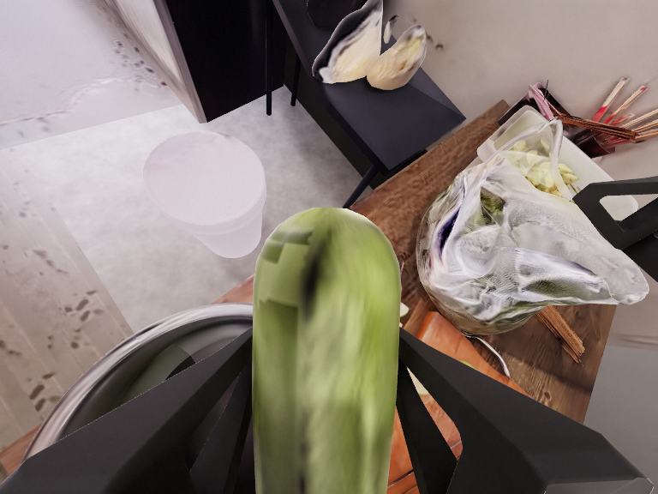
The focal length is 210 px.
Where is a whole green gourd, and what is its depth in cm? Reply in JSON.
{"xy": [350, 328], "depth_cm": 6.2}
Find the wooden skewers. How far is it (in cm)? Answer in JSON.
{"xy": [600, 125], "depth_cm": 50.5}
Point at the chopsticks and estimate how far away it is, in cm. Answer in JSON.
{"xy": [626, 103], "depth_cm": 50.1}
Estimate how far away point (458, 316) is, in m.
0.335
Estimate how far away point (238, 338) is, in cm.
8.5
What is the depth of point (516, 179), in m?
0.379
